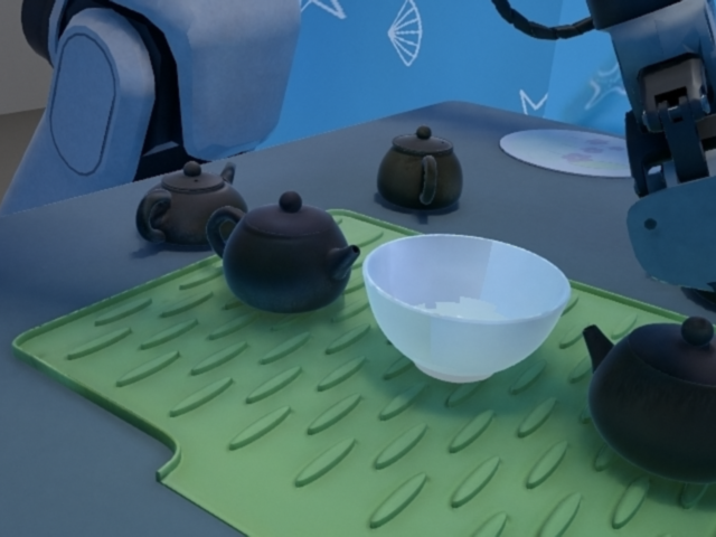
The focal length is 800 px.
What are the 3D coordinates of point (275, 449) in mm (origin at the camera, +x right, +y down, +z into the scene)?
(-39, 85, 378)

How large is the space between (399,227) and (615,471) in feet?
0.989

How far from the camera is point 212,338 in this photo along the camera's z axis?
466 mm

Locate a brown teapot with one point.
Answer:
(655, 421)

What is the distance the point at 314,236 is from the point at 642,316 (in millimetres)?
226

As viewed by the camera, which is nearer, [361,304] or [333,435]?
[333,435]

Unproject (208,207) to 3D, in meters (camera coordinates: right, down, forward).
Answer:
(-0.108, -0.044, 0.580)

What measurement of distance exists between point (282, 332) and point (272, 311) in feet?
0.049

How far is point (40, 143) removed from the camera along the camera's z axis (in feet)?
3.012

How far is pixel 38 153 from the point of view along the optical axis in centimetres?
92.7

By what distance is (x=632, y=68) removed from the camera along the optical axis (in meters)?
0.327

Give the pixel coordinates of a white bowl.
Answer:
(497,298)

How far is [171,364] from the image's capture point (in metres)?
0.440

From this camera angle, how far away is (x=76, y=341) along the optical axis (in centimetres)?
45.5

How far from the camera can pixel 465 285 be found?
1.592 feet

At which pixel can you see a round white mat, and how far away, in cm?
(608, 153), 89.7 cm

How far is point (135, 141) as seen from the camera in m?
0.840

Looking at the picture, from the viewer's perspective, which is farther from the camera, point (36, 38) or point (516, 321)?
point (36, 38)

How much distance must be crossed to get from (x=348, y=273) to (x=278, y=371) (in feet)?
0.289

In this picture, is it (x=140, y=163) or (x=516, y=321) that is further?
(x=140, y=163)
